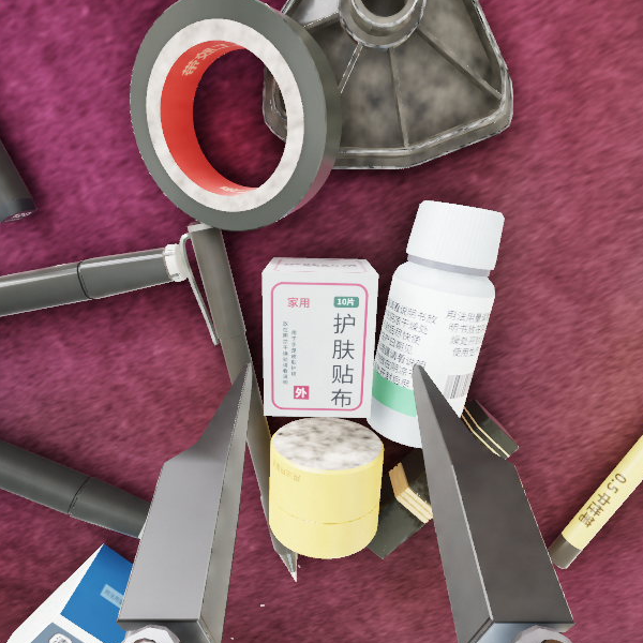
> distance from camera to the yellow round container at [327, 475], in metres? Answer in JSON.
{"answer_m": 0.138}
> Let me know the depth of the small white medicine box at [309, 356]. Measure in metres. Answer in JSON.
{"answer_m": 0.133}
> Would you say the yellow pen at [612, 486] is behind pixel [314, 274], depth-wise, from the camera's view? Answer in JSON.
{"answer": true}
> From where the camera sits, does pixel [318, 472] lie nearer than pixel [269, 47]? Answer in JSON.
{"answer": false}
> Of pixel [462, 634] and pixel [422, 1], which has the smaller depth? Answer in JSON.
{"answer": "pixel [462, 634]"}
